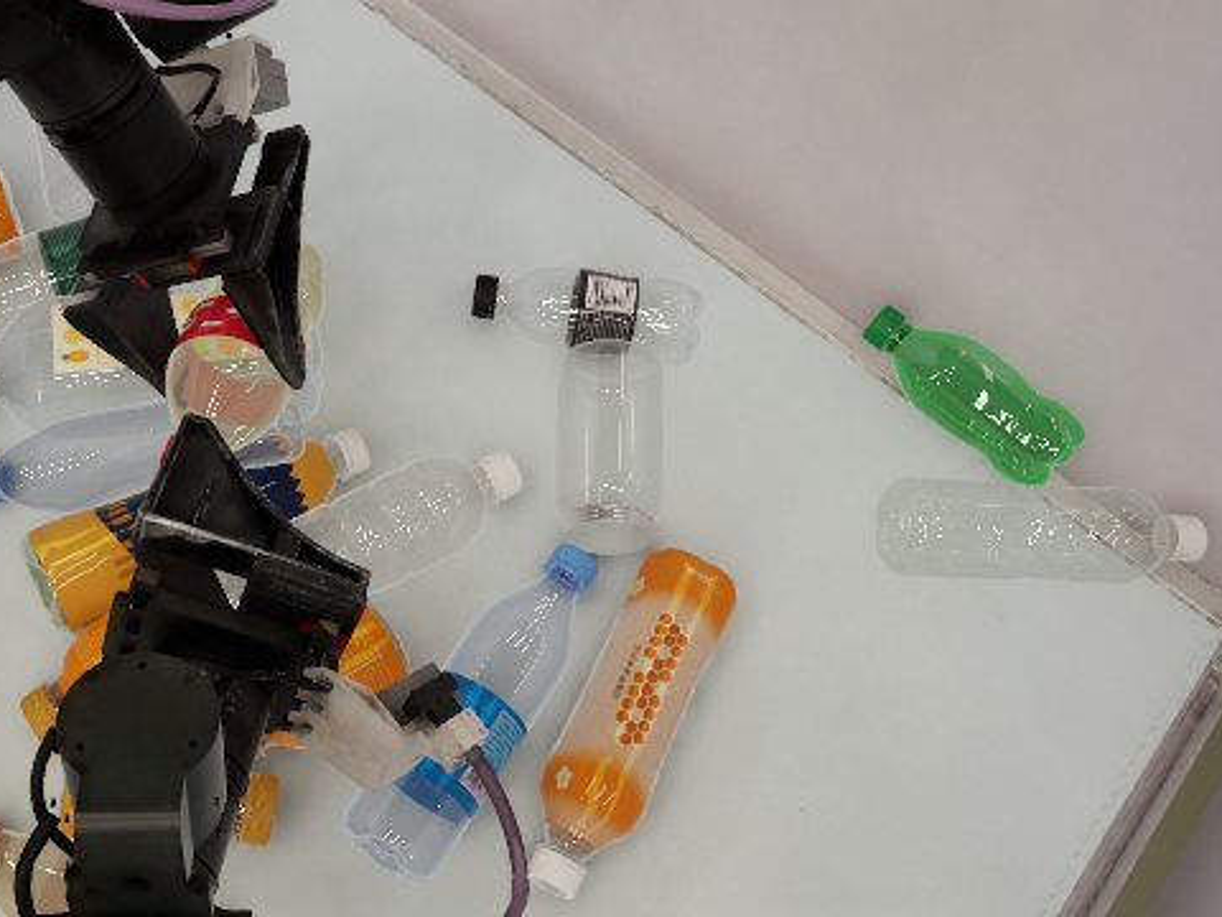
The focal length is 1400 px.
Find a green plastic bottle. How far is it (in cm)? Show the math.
Location: (986, 403)
Edges: (889, 328), (1063, 465)
Size in the image = √((1063 − 889)² + (465 − 328)²) = 221 px
True size ≈ 14.6 cm
Distance = focal length × true size / size in the image = 1400 × 14.6 / 221 = 92.5 cm
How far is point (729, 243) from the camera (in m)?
1.068
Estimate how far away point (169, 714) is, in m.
0.490
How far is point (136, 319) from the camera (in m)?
0.688
